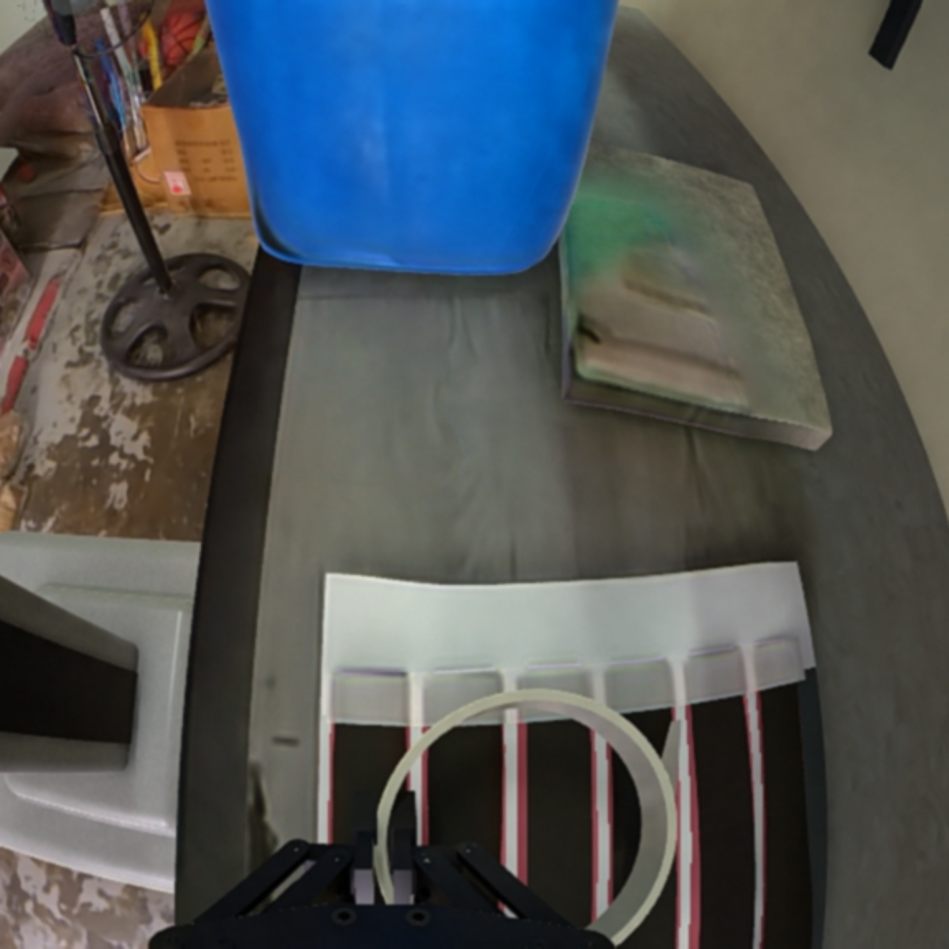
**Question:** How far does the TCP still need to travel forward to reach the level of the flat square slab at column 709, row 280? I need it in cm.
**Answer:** 15.1 cm more.

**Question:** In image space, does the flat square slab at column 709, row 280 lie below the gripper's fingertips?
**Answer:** No.

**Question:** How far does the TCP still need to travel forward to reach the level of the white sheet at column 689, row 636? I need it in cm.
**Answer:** 6.3 cm more.

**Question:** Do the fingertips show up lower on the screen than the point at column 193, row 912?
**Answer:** No.

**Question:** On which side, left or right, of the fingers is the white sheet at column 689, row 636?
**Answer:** Right!

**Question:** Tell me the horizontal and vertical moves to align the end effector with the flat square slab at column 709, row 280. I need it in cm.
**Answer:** Shift it 18.1 cm right and 19.2 cm up.

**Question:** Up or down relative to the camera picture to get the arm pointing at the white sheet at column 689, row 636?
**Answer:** Needs to go up.

